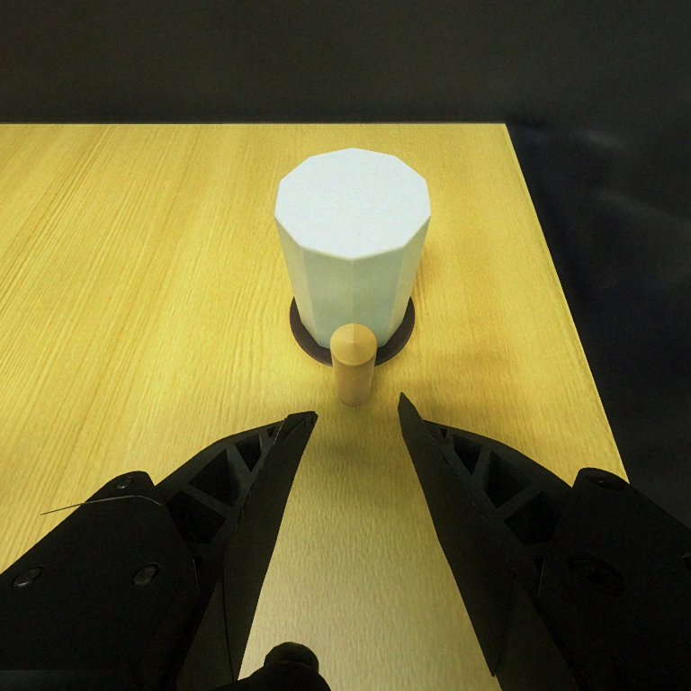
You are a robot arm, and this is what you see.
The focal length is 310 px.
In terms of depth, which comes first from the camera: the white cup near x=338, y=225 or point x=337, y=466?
The white cup near x=338, y=225.
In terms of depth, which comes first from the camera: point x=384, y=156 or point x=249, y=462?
Point x=249, y=462.
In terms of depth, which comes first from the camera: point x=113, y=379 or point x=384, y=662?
Point x=384, y=662.
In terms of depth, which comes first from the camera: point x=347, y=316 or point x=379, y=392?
Point x=347, y=316.
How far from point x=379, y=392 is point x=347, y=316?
2.7 in.
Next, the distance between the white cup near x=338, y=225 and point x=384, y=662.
8.7 in.
